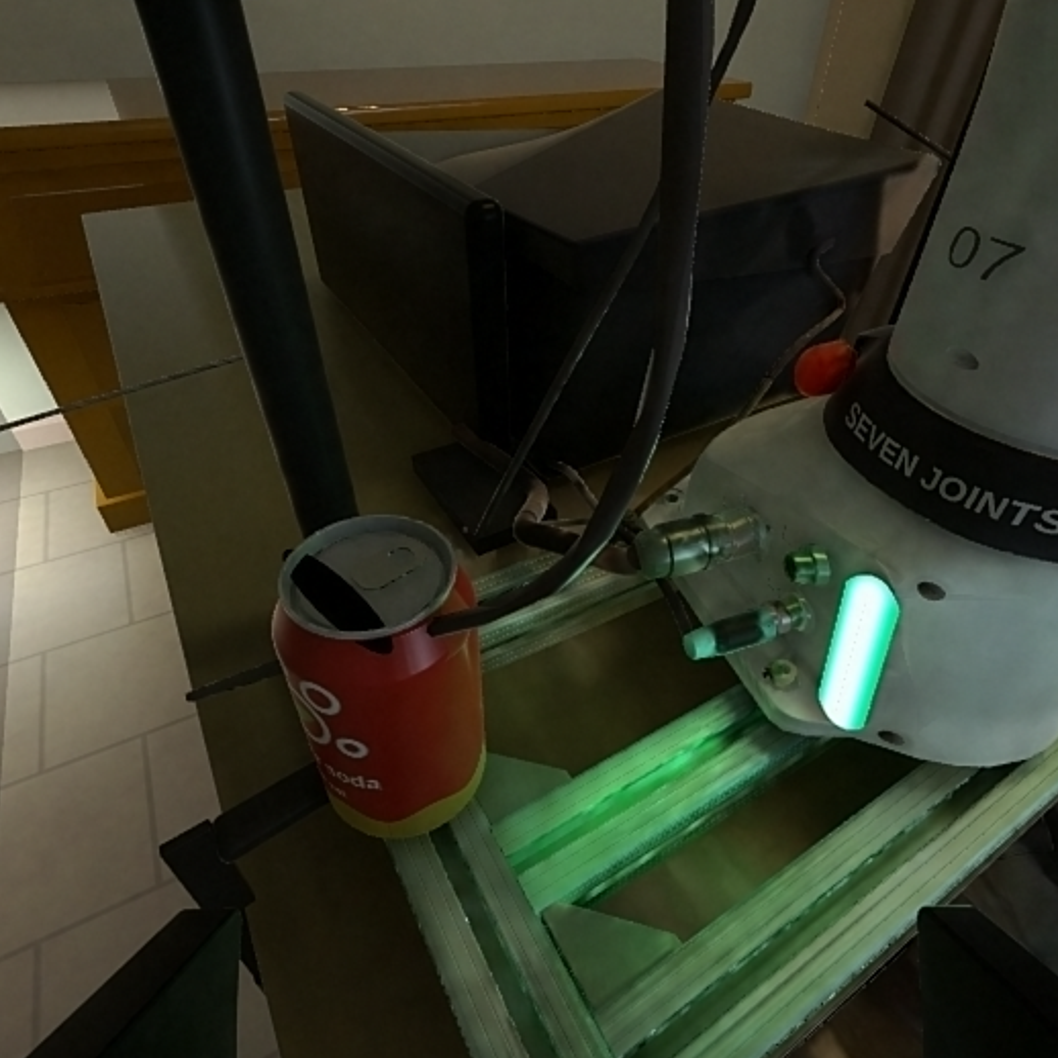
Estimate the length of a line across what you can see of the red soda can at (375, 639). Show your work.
True size ≈ 12.0 cm
Endpoints: (368, 515), (387, 837)
Size in the image = √((387 - 368)² + (837 - 515)²) = 323 px
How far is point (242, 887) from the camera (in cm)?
26.9
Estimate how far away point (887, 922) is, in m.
0.245
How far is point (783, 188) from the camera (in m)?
0.427
